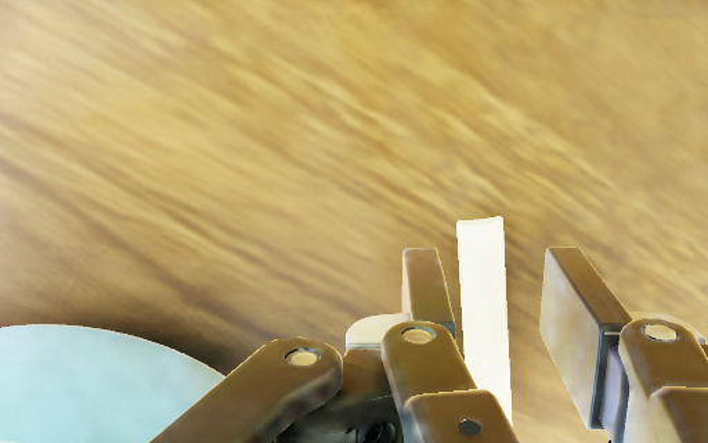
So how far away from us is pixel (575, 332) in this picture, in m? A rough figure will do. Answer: Around 0.14 m.
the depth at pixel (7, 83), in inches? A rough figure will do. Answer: Approximately 6 in.
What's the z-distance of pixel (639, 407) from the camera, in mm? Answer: Roughly 112 mm.
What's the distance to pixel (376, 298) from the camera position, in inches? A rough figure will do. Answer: Close to 8 in.
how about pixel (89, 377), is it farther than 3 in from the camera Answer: yep
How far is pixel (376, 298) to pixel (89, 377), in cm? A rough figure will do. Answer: Around 7 cm, point to point.
